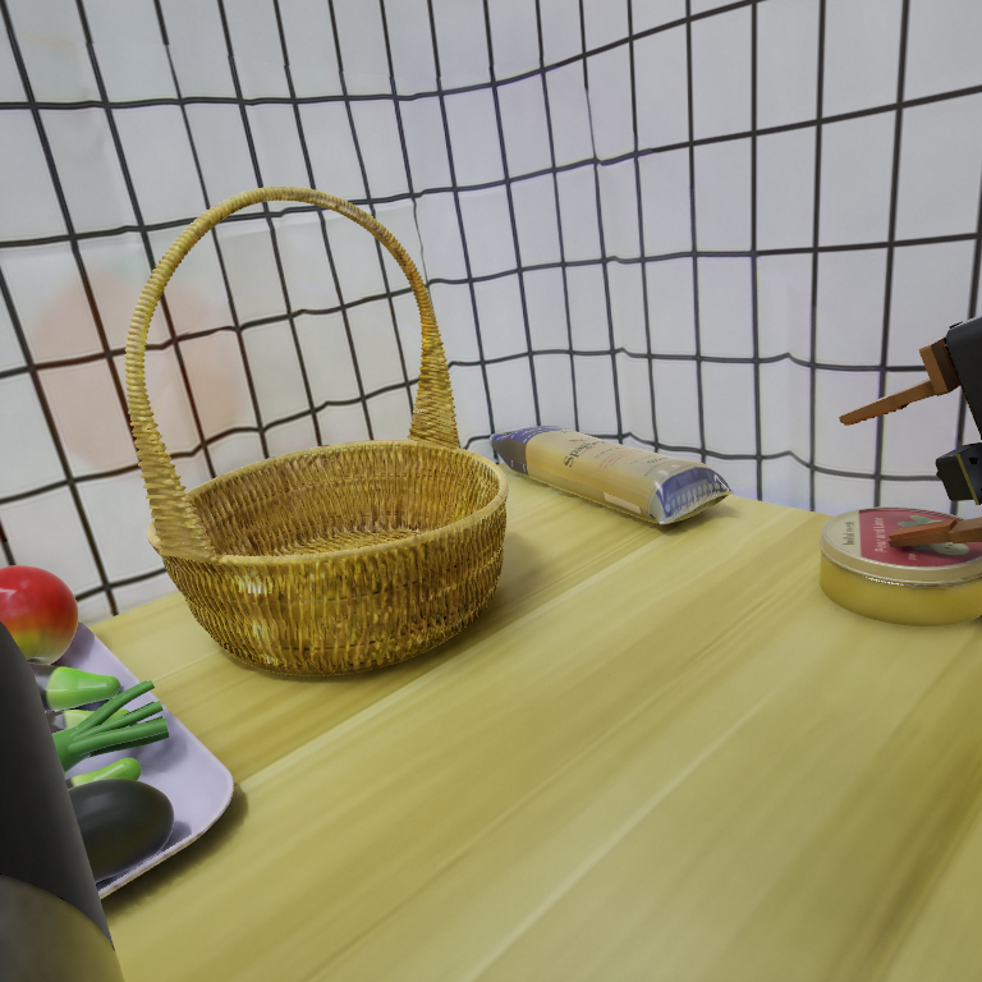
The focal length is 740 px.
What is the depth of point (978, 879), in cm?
27.8
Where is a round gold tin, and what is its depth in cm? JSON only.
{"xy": [866, 600], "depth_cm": 45.0}
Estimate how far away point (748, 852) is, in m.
0.302
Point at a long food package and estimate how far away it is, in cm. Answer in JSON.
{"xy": [572, 472], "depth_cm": 69.1}
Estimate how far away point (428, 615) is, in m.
0.455
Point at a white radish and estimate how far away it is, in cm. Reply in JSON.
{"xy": [100, 733], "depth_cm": 37.4}
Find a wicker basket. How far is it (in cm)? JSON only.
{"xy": [431, 558], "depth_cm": 43.8}
